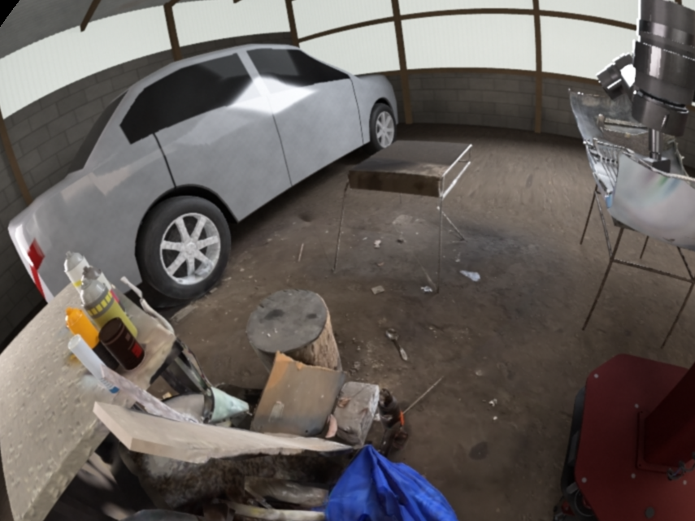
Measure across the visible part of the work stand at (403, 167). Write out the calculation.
Actual size ≈ 51.5 cm
Edges: (364, 160), (459, 178)
Size in the image = √((459 - 364)² + (178 - 160)²) = 97 px
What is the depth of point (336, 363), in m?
1.16
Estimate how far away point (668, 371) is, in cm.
65.9
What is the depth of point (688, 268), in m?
0.89
